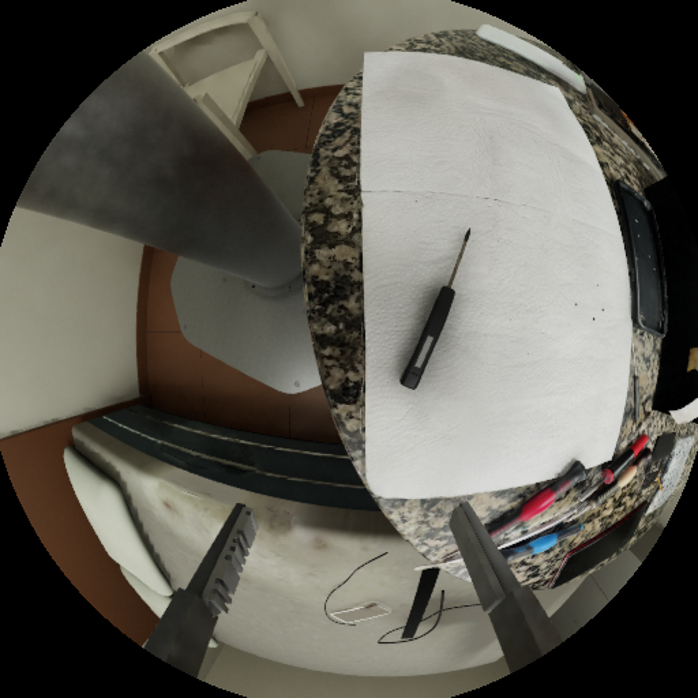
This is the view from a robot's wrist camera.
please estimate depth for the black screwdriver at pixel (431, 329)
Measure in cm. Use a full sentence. The photo places the black screwdriver at pixel (431, 329) at a depth of 12.2 centimetres.
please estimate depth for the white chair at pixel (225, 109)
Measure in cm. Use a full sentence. The photo places the white chair at pixel (225, 109) at a depth of 45.8 centimetres.
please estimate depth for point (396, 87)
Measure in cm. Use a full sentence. The photo places point (396, 87) at a depth of 11.9 centimetres.
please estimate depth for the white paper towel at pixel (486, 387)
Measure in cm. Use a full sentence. The photo places the white paper towel at pixel (486, 387) at a depth of 12.9 centimetres.
